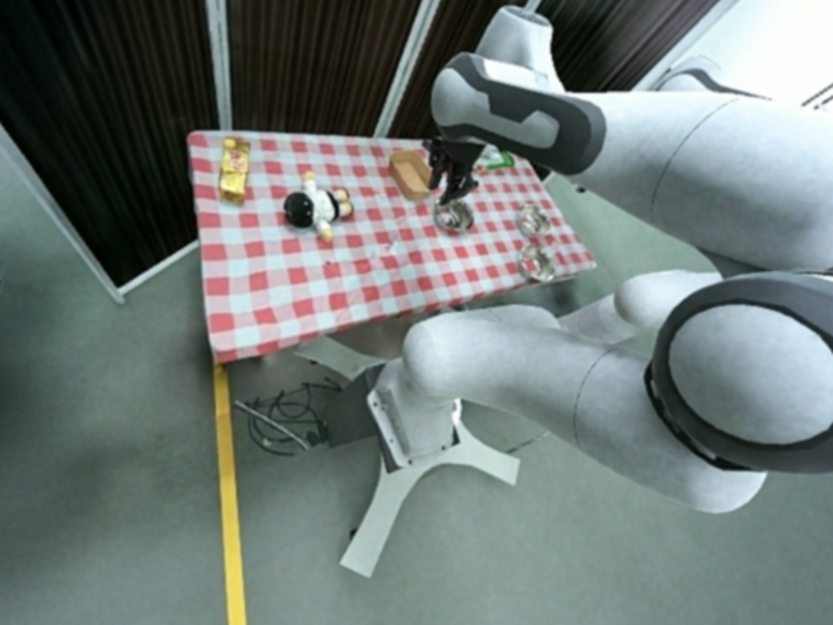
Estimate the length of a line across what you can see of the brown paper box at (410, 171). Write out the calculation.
Physical size: about 17.4 cm
Opposite edges: (397, 150), (425, 197)
Size in the image = sqrt((425 - 397)^2 + (197 - 150)^2) = 55 px
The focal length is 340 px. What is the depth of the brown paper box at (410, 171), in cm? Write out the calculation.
Depth = focal length * physical size / size in the image = 340 * 17.4 / 55 = 107.6 cm
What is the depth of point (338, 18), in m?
0.890
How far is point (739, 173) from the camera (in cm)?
21.8
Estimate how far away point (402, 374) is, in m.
0.651
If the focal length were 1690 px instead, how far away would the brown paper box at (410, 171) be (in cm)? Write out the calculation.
Depth = focal length * physical size / size in the image = 1690 * 17.4 / 55 = 534.7 cm
